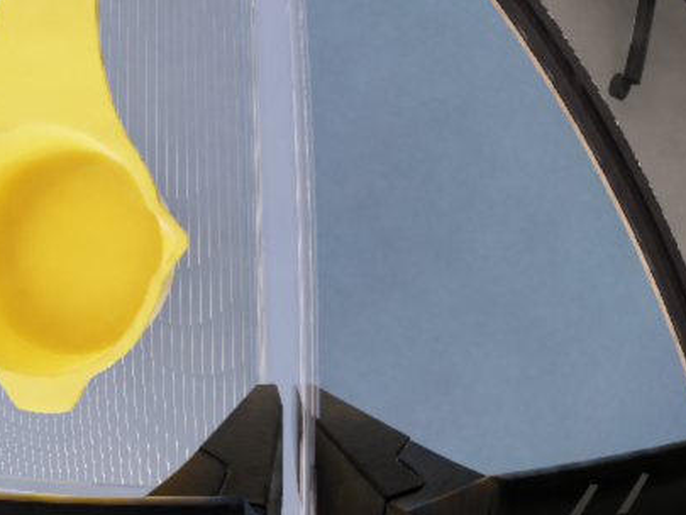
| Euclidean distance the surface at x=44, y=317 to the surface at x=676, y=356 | 27 centimetres |
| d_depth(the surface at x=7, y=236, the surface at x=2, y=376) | 3 centimetres |
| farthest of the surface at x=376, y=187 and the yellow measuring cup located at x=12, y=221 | the surface at x=376, y=187 |
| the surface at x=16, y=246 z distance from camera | 17 centimetres |
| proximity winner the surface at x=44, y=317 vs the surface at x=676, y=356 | the surface at x=44, y=317 |
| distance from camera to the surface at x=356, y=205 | 23 centimetres |
